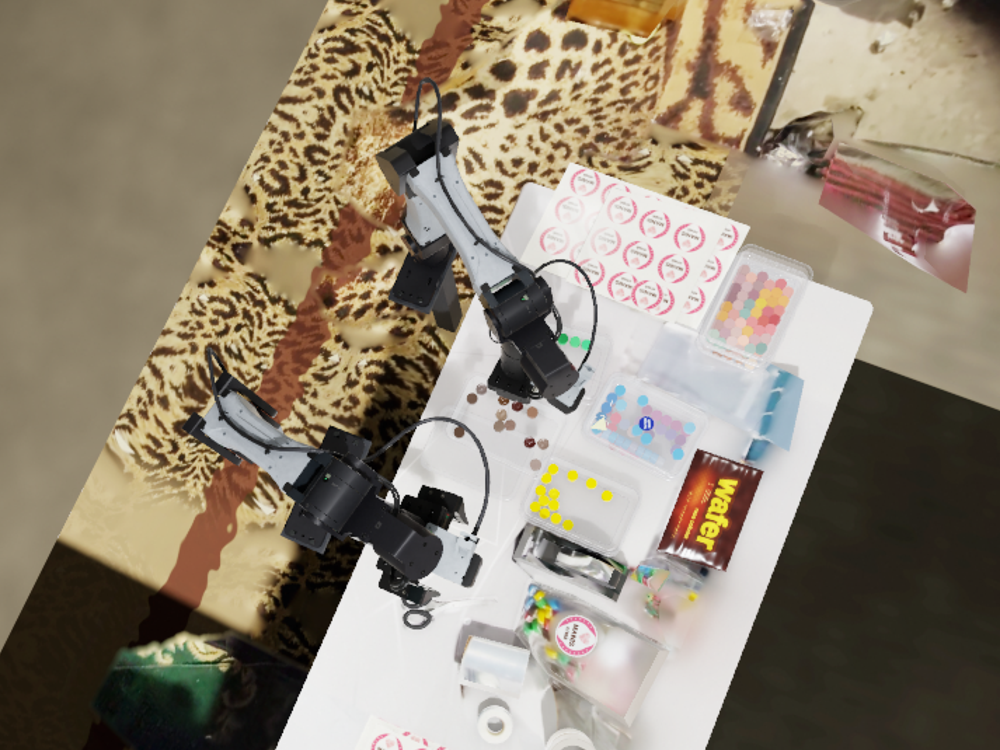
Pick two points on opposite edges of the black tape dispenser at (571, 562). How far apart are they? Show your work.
True size ≈ 17.8 cm
Edge pixels: (520, 540), (624, 585)
Size in the image = √((624 - 520)² + (585 - 540)²) = 113 px
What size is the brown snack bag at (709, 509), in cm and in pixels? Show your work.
True size ≈ 17.6 cm
Edge pixels: (691, 560), (729, 459)
Size in the image = √((729 - 691)² + (560 - 459)²) = 108 px
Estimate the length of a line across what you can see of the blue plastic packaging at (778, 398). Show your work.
True size ≈ 11.6 cm
Edge pixels: (770, 441), (785, 370)
Size in the image = √((785 - 770)² + (441 - 370)²) = 73 px
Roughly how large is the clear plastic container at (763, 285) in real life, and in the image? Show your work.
True size ≈ 17.5 cm
Edge pixels: (734, 351), (779, 255)
Size in the image = √((779 - 734)² + (351 - 255)²) = 106 px
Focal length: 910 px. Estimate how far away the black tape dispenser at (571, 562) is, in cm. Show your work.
Depth = focal length × true size / size in the image = 910 × 17.8 / 113 = 143.3 cm
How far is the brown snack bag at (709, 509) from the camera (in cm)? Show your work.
Depth = focal length × true size / size in the image = 910 × 17.6 / 108 = 148.3 cm
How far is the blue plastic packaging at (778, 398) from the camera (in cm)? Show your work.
Depth = focal length × true size / size in the image = 910 × 11.6 / 73 = 144.6 cm
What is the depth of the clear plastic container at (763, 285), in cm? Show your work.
Depth = focal length × true size / size in the image = 910 × 17.5 / 106 = 150.2 cm
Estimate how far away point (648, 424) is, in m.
1.443
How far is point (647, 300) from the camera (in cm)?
154.2
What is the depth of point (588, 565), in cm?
136.3
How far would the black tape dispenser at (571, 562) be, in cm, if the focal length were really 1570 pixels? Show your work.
Depth = focal length × true size / size in the image = 1570 × 17.8 / 113 = 247.3 cm
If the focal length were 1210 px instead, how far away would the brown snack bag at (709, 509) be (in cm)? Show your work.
Depth = focal length × true size / size in the image = 1210 × 17.6 / 108 = 197.2 cm
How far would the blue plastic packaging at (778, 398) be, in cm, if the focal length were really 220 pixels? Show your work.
Depth = focal length × true size / size in the image = 220 × 11.6 / 73 = 35.0 cm
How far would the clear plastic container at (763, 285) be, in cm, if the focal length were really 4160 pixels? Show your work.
Depth = focal length × true size / size in the image = 4160 × 17.5 / 106 = 686.8 cm
